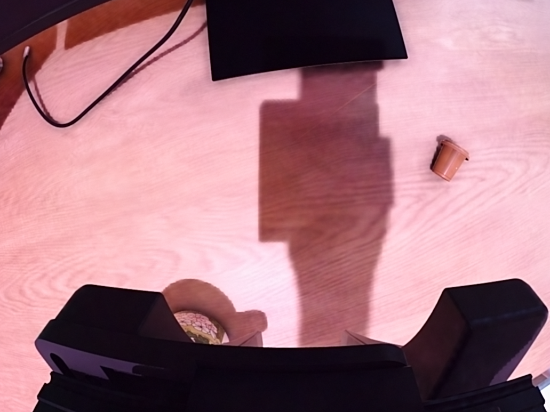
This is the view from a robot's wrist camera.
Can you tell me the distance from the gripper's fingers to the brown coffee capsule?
7.5 inches
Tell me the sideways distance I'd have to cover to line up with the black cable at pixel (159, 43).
left by 4.5 inches
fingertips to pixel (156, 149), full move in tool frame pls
left by 5.2 inches, up by 2.3 inches, forward by 5.9 inches
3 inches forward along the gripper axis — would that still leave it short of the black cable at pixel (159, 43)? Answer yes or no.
yes
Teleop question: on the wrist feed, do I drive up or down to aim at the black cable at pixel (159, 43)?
up
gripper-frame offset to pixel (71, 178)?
left by 9.2 inches, up by 1.4 inches, forward by 5.5 inches
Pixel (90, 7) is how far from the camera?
5.9 inches
